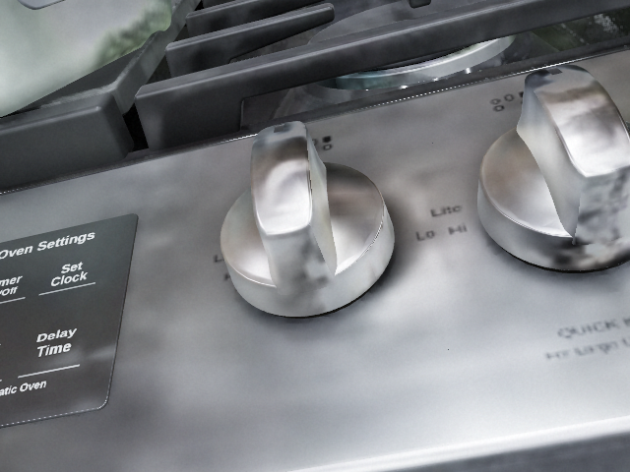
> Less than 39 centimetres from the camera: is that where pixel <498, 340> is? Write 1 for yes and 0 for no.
1
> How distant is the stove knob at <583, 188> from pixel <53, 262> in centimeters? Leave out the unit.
17.0
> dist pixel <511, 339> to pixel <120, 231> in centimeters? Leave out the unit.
13.6
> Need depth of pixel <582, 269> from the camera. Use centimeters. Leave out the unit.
17.1
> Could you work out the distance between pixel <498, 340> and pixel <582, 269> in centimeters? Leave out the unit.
2.9
